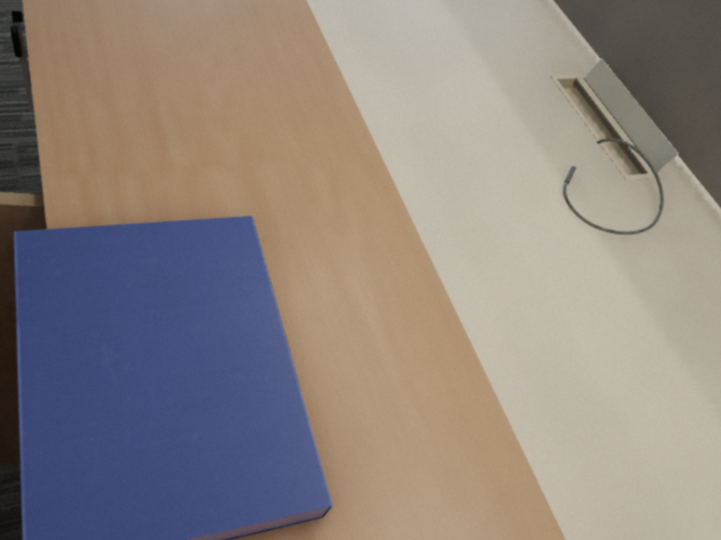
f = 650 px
Q1. If I drew a straight line from the blue folder @ (208, 441) to the spot at (645, 90), how long would it be?
A1. 114.9 cm

Q2. What depth would a depth sensor at the camera report for the blue folder @ (208, 441)?
A2. 53.8 cm

Q3. Distance between the spot at (204, 346) and the spot at (191, 199) please
A3. 21.5 cm

Q4. What depth does the camera see the spot at (129, 518) at?
A4. 48.6 cm

